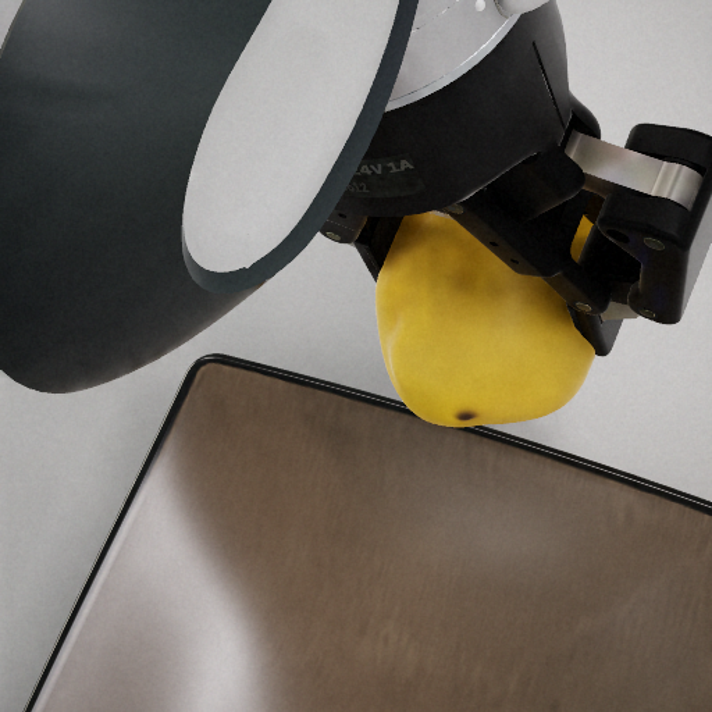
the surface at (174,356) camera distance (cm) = 77.1
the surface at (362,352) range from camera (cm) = 75.4
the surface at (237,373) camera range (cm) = 68.9
